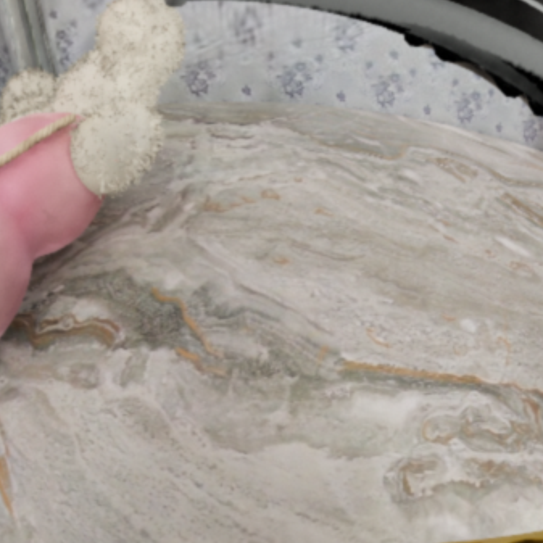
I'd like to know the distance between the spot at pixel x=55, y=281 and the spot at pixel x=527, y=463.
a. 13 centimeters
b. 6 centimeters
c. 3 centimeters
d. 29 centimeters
d
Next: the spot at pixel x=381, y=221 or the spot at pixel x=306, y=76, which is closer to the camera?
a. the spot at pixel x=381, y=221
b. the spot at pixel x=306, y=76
a
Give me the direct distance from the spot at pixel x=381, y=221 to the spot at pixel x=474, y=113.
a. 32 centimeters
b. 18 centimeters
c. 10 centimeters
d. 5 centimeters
a
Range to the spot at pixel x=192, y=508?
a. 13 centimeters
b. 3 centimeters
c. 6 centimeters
a
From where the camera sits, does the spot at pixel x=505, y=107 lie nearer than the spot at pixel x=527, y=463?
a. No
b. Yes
a
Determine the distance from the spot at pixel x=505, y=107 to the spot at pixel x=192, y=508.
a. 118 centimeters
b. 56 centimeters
b
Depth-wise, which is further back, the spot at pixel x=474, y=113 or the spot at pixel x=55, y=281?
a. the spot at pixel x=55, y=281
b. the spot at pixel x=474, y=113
b
